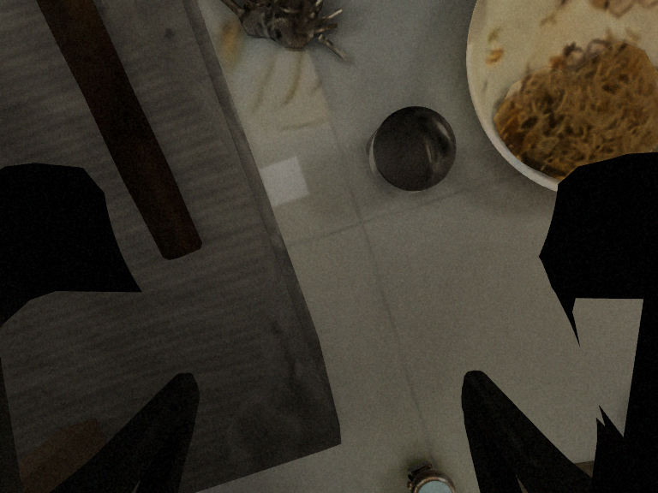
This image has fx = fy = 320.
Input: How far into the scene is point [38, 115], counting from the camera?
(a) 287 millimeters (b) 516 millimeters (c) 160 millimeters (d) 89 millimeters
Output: (a) 287 millimeters
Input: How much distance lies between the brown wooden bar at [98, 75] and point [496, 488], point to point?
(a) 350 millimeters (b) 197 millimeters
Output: (a) 350 millimeters
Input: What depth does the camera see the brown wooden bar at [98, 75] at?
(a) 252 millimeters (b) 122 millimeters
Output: (a) 252 millimeters
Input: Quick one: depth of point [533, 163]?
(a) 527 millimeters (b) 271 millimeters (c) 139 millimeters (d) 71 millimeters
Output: (b) 271 millimeters
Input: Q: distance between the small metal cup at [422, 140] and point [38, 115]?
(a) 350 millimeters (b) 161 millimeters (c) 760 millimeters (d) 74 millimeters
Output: (a) 350 millimeters
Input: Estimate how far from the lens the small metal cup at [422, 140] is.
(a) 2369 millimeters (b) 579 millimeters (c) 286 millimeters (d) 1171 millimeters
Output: (c) 286 millimeters
